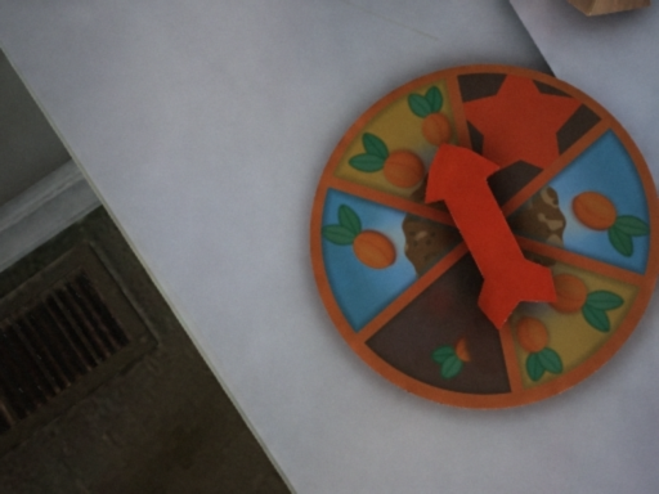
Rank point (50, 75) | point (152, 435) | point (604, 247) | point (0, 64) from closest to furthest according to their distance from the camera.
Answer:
point (604, 247) < point (50, 75) < point (0, 64) < point (152, 435)

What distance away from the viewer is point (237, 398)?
1.344 feet

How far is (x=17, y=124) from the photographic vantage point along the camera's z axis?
1367mm

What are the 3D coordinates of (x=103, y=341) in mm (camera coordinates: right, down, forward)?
(-234, 98, 1522)

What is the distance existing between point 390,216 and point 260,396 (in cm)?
6.2

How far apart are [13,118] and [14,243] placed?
22.1 cm

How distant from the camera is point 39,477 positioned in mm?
1507

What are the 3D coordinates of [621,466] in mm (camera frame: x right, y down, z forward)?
(79, 59, 396)

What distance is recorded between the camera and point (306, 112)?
423 millimetres

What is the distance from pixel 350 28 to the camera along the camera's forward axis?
0.427 meters

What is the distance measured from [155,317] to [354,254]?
1.134 metres

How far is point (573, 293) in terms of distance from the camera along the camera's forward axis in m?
0.402

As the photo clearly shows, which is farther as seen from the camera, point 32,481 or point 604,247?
point 32,481

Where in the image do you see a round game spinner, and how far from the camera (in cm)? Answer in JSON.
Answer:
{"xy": [469, 214], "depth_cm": 40.3}

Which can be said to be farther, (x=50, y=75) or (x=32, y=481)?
(x=32, y=481)

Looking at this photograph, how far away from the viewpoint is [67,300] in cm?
153.9

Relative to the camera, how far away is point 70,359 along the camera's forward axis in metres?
1.527
